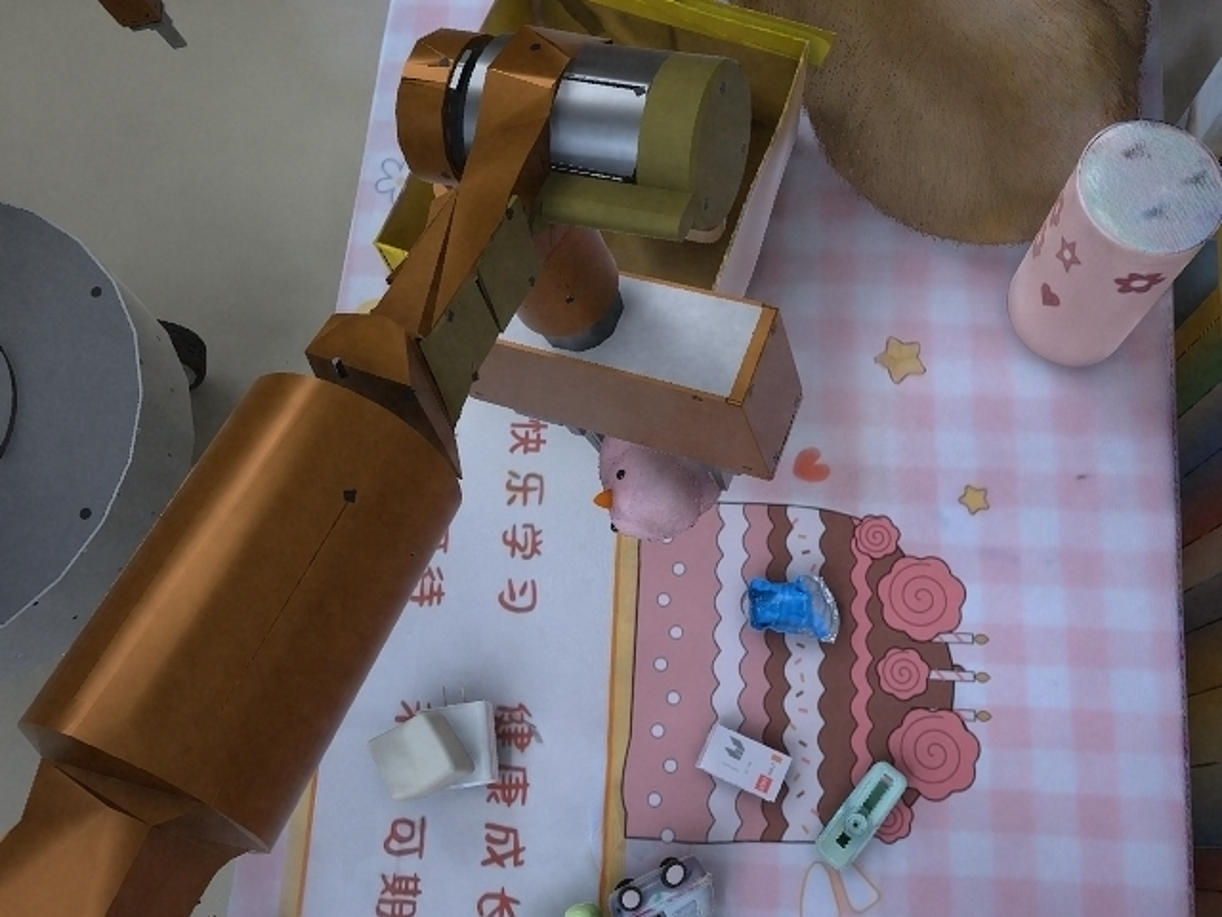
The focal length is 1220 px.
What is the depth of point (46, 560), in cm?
122.6
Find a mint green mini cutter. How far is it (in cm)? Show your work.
Position in the image: (852, 828)
Opposite edges: (826, 861), (895, 770)
Size in the image = √((895 − 826)² + (861 − 770)²) = 114 px
True size ≈ 6.8 cm
Distance from the camera = focal length × true size ÷ size in the image = 1220 × 6.8 ÷ 114 = 72.8 cm
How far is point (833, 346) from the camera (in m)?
0.84
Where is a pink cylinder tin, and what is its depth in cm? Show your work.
Position in the image: (1070, 276)
Opposite edges: (1027, 250), (1141, 317)
Size in the image = √((1141 − 1027)² + (317 − 250)²) = 132 px
True size ≈ 8.2 cm
Distance from the camera = focal length × true size ÷ size in the image = 1220 × 8.2 ÷ 132 = 75.8 cm
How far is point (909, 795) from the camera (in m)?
0.75
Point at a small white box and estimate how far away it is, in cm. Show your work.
Position in the image: (741, 759)
Opposite edges: (704, 744), (782, 780)
Size in the image = √((782 − 704)² + (780 − 744)²) = 86 px
True size ≈ 5.2 cm
Distance from the camera = focal length × true size ÷ size in the image = 1220 × 5.2 ÷ 86 = 73.8 cm
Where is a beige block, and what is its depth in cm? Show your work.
Position in the image: (422, 749)
Opposite edges: (382, 777), (458, 737)
Size in the image = √((458 − 382)² + (777 − 737)²) = 86 px
True size ≈ 5.0 cm
Distance from the camera = focal length × true size ÷ size in the image = 1220 × 5.0 ÷ 86 = 70.9 cm
